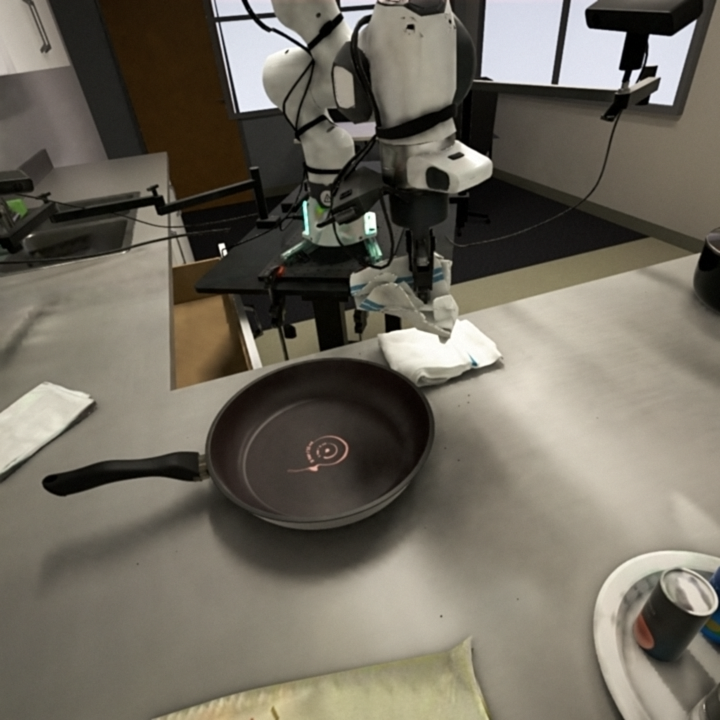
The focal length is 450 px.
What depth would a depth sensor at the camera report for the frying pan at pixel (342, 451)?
0.652 m
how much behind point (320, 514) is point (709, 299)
0.305 m
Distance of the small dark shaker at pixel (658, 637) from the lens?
0.401 m
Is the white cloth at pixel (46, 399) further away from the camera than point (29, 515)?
yes
